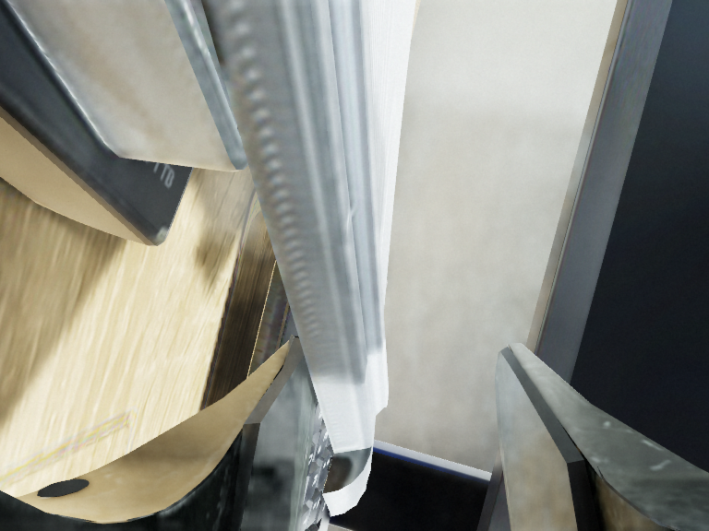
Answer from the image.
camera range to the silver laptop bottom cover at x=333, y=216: 0.087 m
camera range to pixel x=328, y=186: 0.082 m
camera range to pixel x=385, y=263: 0.188 m
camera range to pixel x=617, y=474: 0.079 m
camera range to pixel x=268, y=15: 0.061 m
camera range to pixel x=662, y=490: 0.073 m
